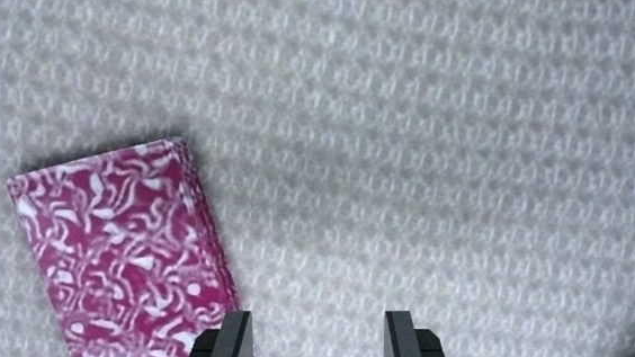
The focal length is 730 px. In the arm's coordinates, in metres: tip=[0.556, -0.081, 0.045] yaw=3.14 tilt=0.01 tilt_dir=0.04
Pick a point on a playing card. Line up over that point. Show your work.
Playing card: pixel (197, 181)
Where the gripper would land: (322, 261)
Gap right in the image ≈ -0.042 m
Gap up in the image ≈ 0.031 m
Image right, in the arm's axes = (cos(yaw), sin(yaw)) = (cos(3.14), sin(3.14)) = (-1.000, 0.002)
Image up, in the arm's axes = (-sin(yaw), cos(yaw)) = (-0.002, -1.000)
Move = gap right * image right + gap up * image up = -0.042 * (-1.000, 0.002) + 0.031 * (-0.002, -1.000) = (0.042, -0.031) m
Goal = tip + move = (0.556, -0.081) + (0.042, -0.031) = (0.598, -0.112) m
Distance to move = sqrt(0.042^2 + (-0.031)^2) = 0.052 m
Lined up before the move (within 0.02 m)? 0.052 >= 0.02, so no
